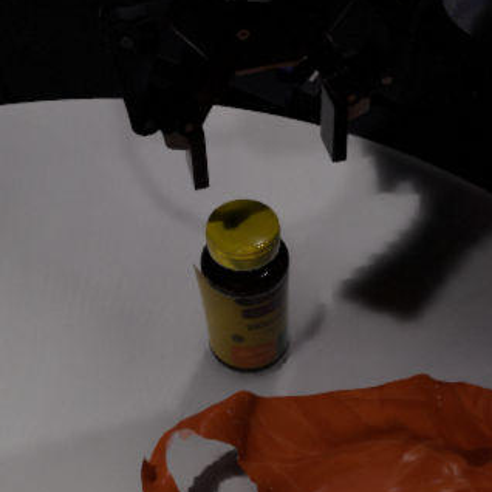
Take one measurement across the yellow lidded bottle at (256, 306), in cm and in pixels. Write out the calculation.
Physical span ≈ 4.9 cm
Opposite edges: (204, 310), (289, 304)
Span in pixels = √((289 - 204)² + (310 - 304)²) = 85 px
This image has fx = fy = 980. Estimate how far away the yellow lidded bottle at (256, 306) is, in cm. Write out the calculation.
Depth = focal length · physical span / span in pixels = 980 · 4.9 / 85 = 56.5 cm
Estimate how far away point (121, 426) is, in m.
0.563
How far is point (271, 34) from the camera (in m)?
0.428
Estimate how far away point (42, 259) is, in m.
0.655
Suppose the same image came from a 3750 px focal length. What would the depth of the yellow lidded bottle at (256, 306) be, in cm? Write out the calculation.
Depth = focal length · physical span / span in pixels = 3750 · 4.9 / 85 = 216.2 cm
